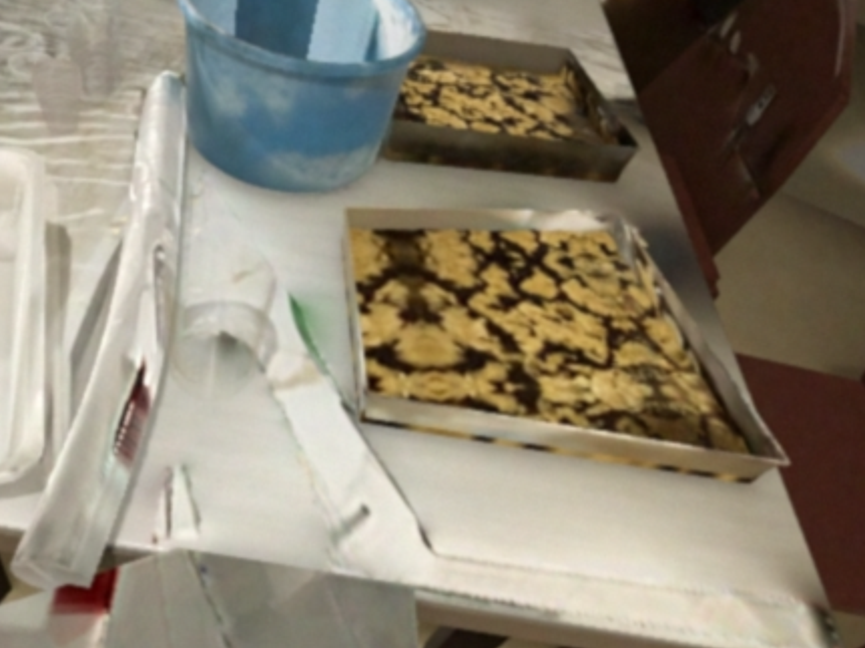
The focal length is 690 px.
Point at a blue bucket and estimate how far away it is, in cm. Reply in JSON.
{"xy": [281, 87], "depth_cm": 63.8}
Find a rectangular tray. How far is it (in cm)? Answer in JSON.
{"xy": [637, 394], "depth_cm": 61.8}
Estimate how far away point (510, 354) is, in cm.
61.7
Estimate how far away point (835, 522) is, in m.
0.973
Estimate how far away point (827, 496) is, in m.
1.003
